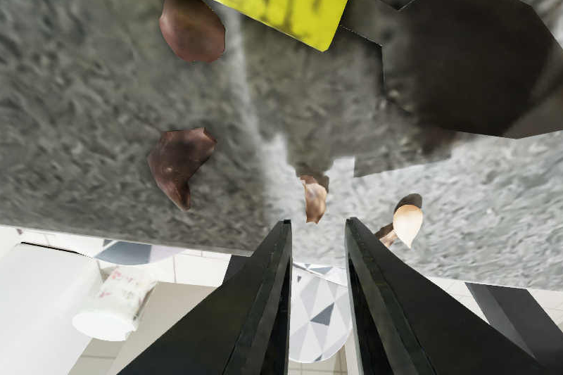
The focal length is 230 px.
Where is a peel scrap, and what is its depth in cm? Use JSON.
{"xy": [184, 162], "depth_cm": 10.7}
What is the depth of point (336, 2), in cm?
6.5
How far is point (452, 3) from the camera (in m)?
0.08
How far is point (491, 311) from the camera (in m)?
0.38
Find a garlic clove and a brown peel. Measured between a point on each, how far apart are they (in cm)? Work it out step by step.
Garlic clove: pixel (410, 217), depth: about 11.8 cm
Brown peel: pixel (313, 206), depth: about 12.2 cm
Gap across the image: about 4.9 cm
Depth gap = 12.2 - 11.8 = 0.4 cm
Distance = sqrt(gap across the image^2 + depth gap^2) = sqrt(4.9^2 + 0.4^2) = 4.9 cm
